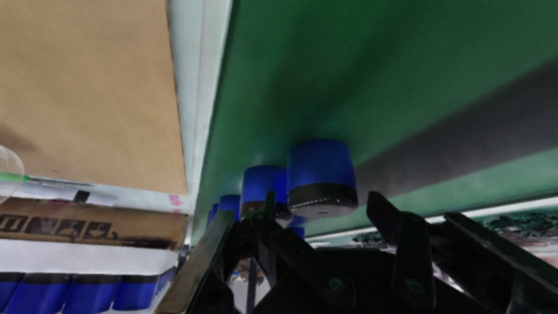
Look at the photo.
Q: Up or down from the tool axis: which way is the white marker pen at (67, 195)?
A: Go down.
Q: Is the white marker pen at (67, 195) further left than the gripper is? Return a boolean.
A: true
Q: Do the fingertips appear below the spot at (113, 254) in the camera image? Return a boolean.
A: False.
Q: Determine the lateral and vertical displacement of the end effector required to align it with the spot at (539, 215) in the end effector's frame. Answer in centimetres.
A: You'd move 38 centimetres right and 9 centimetres down.
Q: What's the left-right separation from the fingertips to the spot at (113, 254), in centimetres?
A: 30 centimetres left, more or less.
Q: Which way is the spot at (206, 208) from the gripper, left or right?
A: Easy: left.
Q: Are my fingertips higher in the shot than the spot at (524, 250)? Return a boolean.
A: True.
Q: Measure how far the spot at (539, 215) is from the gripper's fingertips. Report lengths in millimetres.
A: 410 millimetres away.
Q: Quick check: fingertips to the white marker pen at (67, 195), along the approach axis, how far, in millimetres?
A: About 74 millimetres, forward only.
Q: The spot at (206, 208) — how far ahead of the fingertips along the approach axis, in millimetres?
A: Estimated 204 millimetres.
